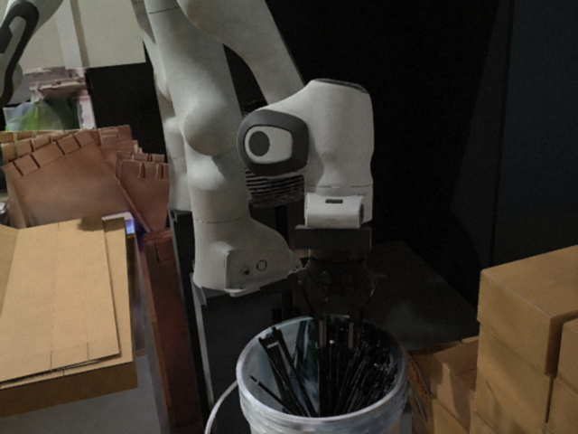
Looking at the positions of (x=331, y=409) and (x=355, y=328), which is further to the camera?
(x=331, y=409)

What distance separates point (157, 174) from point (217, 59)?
0.777 metres

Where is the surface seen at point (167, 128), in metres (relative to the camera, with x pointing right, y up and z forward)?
(-0.305, 0.221, 1.489)

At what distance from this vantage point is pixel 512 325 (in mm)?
579

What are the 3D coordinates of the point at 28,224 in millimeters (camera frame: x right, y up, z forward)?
(-740, -22, 1683)

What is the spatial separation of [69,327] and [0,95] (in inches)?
23.31

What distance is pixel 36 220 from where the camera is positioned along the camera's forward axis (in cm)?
168.4

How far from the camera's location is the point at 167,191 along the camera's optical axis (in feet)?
5.759

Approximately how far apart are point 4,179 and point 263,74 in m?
1.240

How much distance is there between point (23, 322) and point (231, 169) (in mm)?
488

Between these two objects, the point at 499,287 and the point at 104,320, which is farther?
the point at 104,320

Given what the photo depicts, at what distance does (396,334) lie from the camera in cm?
237.5

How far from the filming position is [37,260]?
1363 mm

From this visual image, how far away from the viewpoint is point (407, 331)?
2.388 meters

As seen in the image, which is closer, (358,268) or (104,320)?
(358,268)

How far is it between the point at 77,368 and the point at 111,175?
79.2 cm

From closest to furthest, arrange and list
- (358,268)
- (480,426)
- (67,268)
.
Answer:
(480,426) < (358,268) < (67,268)

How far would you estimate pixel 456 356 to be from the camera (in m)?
0.771

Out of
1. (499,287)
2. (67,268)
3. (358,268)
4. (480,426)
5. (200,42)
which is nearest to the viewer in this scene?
(499,287)

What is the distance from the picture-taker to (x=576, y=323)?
51.7cm

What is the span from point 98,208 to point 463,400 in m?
1.263

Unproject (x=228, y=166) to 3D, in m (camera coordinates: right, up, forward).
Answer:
(-0.112, 0.094, 1.110)

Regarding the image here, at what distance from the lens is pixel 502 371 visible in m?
0.614
